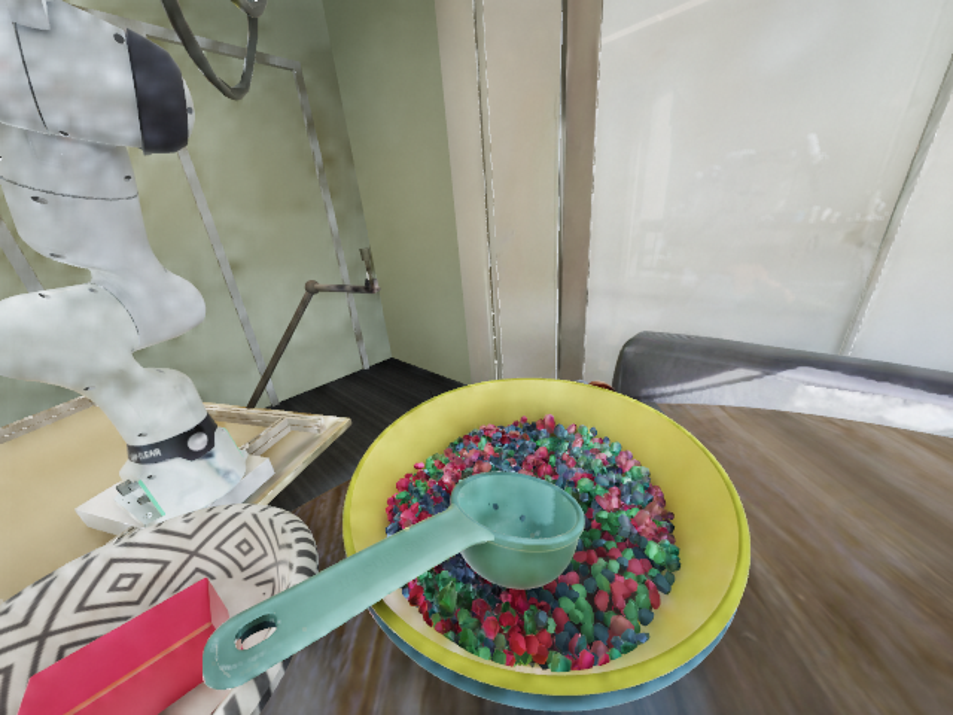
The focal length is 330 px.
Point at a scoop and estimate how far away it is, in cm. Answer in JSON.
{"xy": [490, 544], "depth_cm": 12.9}
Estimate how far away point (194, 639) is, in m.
0.14
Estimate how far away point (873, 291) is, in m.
1.02
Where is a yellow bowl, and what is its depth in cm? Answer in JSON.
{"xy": [721, 565], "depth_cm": 11.5}
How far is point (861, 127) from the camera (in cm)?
94.7
